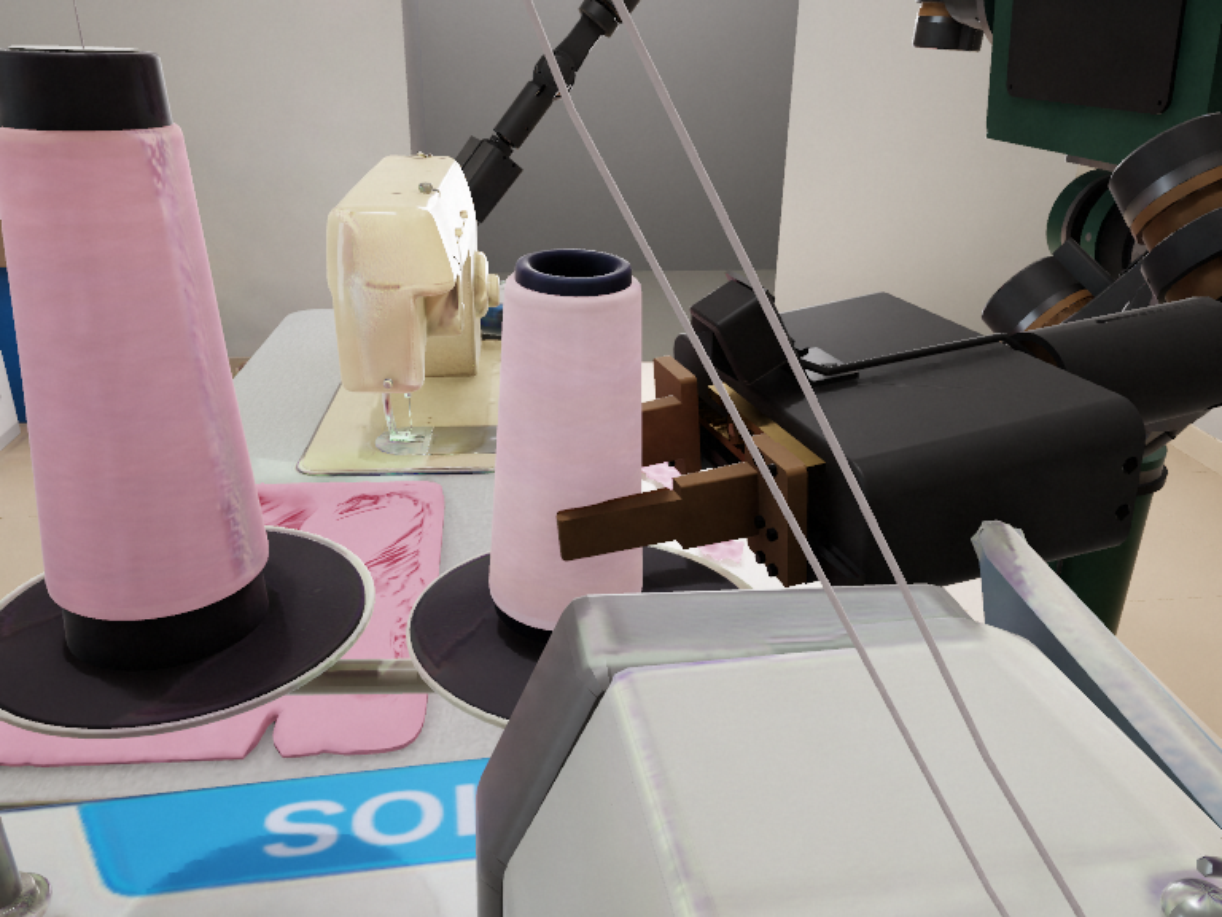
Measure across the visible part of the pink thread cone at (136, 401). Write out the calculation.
Physical size ≈ 17.2 cm
Opposite edges: (93, 46), (169, 666)
Size in pixels = √((169 - 93)² + (666 - 46)²) = 625 px
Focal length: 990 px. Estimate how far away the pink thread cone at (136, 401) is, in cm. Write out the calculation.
Distance from the camera = focal length · physical size / size in pixels = 990 · 17.2 / 625 = 27.2 cm
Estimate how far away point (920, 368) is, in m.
0.313
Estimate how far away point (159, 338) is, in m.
0.267
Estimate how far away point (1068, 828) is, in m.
0.154
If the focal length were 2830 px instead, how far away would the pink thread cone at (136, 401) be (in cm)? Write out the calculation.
Distance from the camera = focal length · physical size / size in pixels = 2830 · 17.2 / 625 = 77.9 cm
